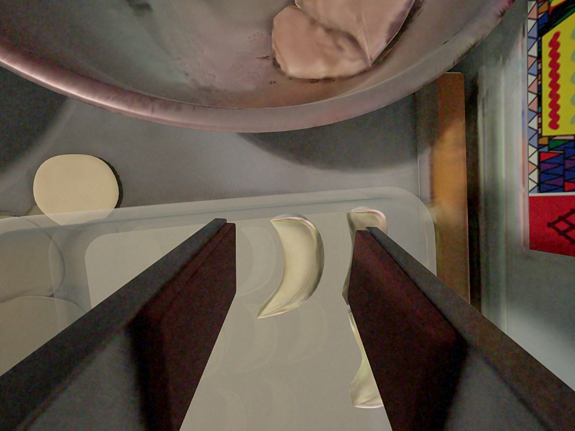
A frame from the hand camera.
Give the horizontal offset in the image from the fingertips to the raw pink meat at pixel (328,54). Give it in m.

Right: 0.023 m.

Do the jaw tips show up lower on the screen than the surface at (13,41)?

Yes.

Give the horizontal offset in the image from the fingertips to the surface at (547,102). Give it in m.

Right: 0.167 m.

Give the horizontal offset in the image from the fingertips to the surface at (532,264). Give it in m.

Right: 0.178 m.

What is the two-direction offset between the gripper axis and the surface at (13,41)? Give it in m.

Left: 0.094 m, then up: 0.068 m.

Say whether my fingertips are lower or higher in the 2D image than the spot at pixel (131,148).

Lower.

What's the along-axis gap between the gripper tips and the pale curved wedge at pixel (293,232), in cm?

6.3 cm.

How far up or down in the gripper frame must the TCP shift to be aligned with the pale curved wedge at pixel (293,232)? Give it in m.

Down: 0.012 m.

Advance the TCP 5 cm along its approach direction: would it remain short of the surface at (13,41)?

No.

